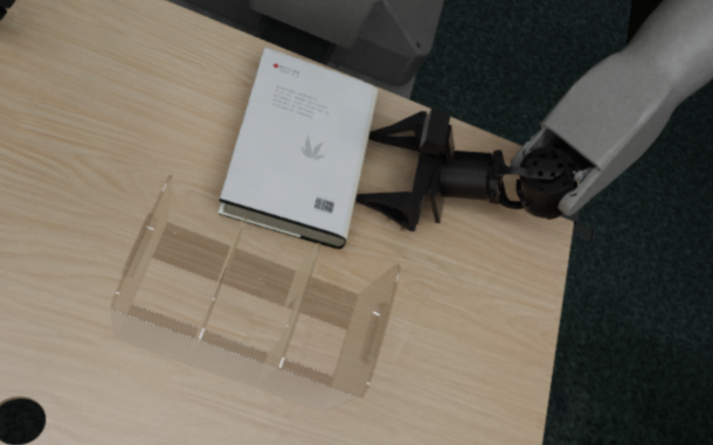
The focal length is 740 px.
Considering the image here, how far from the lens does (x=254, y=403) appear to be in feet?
2.579

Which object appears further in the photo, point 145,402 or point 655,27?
point 655,27

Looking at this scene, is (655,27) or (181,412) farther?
(655,27)

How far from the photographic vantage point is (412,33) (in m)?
1.339

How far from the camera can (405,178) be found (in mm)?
936

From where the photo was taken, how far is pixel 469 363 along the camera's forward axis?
2.870 feet

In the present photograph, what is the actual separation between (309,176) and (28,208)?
0.992ft

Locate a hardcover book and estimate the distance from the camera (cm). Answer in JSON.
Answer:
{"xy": [283, 176], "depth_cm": 84.2}

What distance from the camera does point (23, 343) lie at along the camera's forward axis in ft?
2.427

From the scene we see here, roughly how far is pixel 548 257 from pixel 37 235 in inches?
24.04

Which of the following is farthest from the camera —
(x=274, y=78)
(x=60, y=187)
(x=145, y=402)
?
(x=274, y=78)

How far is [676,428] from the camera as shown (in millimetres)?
1671

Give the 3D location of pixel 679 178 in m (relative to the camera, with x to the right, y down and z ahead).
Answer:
(0.843, -0.116, 1.933)

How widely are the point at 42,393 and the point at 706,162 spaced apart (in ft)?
5.883

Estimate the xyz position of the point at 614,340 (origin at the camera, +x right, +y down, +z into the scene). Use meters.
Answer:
(0.591, 0.271, 1.702)

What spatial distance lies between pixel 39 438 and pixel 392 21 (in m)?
0.901

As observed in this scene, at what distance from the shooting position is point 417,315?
87.6 cm

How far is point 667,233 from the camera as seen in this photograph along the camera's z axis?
185.8 centimetres

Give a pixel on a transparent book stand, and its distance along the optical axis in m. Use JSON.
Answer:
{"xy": [365, 322], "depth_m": 0.771}
